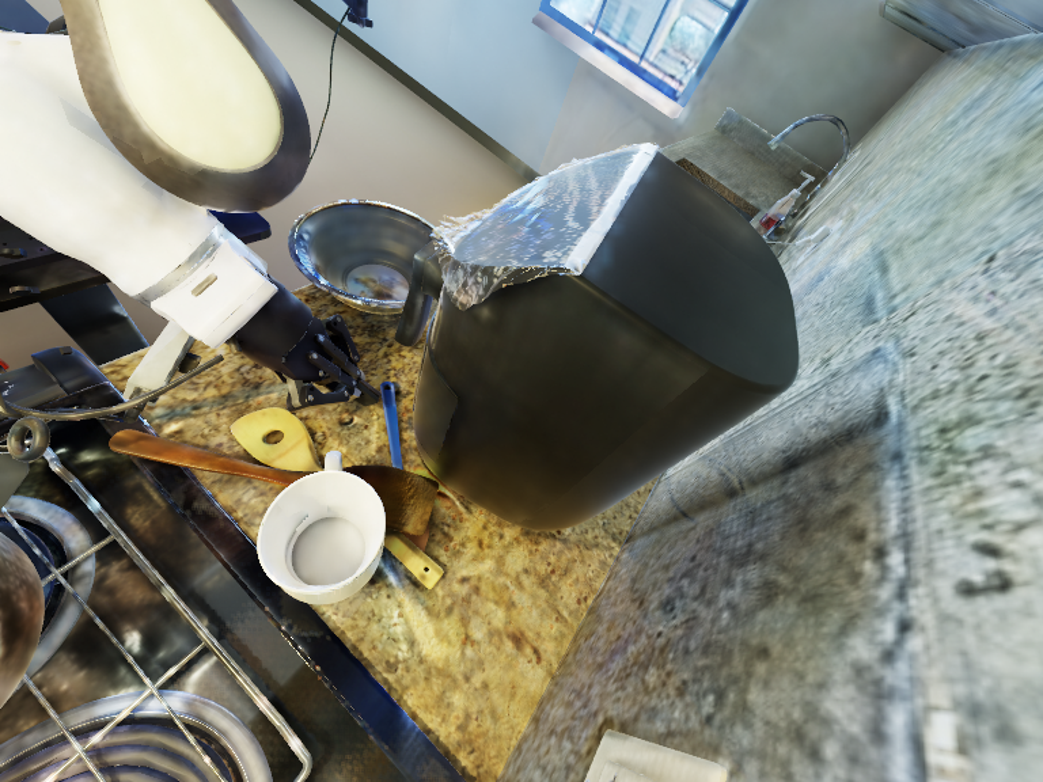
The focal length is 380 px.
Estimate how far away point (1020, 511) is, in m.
0.16
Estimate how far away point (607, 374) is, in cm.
24.2
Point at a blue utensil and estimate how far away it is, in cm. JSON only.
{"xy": [393, 436], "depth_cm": 48.9}
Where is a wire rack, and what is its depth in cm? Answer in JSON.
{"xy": [135, 553], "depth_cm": 32.4}
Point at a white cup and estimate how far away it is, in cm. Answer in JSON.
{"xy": [319, 535], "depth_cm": 37.0}
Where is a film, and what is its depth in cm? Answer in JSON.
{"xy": [531, 245], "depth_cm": 24.9}
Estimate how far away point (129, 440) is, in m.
0.37
